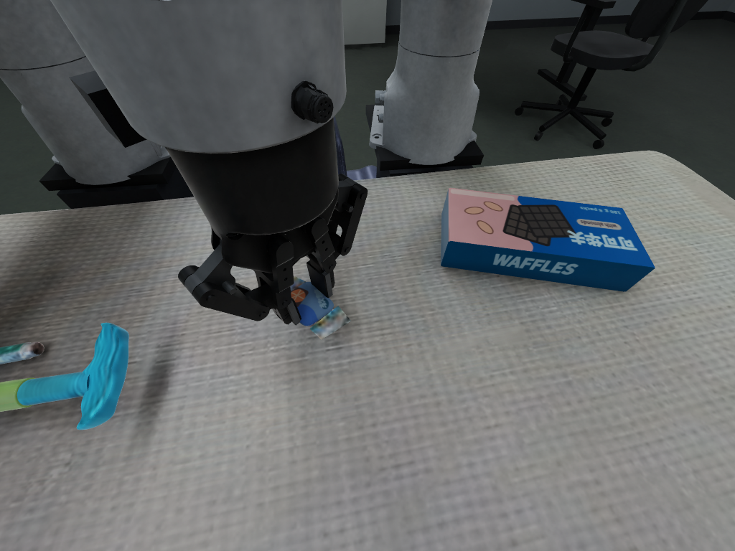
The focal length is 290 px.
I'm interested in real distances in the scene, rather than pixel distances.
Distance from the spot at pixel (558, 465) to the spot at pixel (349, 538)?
16.9 cm
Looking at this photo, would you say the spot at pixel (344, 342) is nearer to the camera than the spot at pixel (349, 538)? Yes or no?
No
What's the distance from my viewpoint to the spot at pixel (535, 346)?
29.3 cm
